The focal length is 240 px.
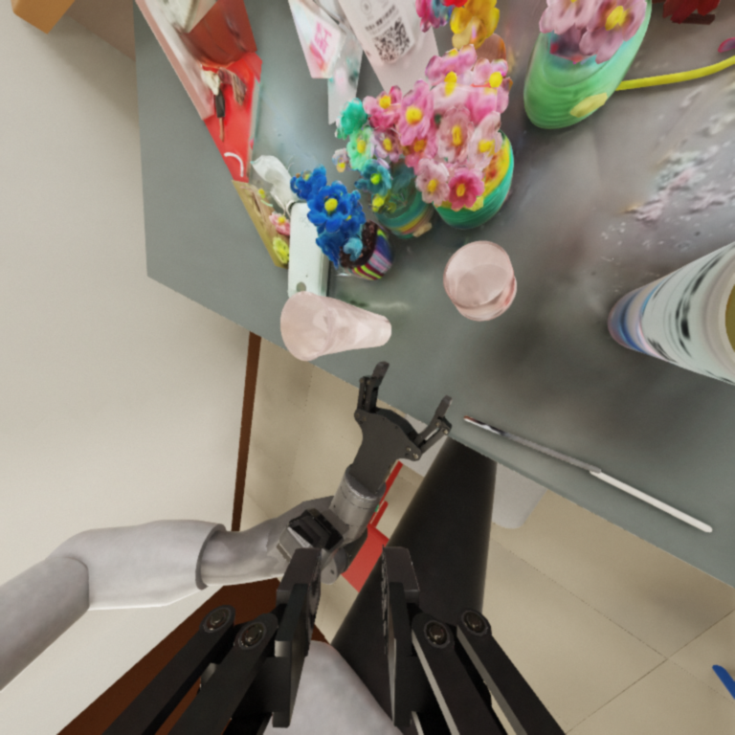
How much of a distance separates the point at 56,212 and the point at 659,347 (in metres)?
1.57

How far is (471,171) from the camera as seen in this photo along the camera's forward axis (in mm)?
192

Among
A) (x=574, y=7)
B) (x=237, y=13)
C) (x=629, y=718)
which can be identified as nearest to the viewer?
(x=574, y=7)

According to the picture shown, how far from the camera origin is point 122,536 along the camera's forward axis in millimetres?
308

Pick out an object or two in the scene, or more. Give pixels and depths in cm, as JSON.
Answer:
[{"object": "drink cup", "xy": [667, 305], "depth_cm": 12.9}, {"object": "green pot", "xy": [555, 83], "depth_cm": 20.1}, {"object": "striped pot", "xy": [350, 245], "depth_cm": 26.4}, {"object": "teal pot", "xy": [471, 167], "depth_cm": 20.7}]

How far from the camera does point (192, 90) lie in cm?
46.5

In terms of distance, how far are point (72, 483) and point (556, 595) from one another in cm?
228.3

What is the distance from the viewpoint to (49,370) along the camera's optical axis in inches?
38.29

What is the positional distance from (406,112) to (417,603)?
0.29 m

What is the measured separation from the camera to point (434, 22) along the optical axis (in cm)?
17.9

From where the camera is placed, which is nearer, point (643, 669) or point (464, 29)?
point (464, 29)

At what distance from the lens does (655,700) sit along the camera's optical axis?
2.760 ft

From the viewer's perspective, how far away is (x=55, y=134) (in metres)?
0.78

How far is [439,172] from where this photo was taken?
0.654ft

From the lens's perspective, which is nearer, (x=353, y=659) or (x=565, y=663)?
(x=353, y=659)

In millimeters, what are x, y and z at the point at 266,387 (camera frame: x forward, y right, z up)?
(1789, -768, -149)

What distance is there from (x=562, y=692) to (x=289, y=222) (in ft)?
6.50

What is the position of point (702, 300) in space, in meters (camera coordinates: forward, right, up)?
(0.103, 0.146, 0.029)
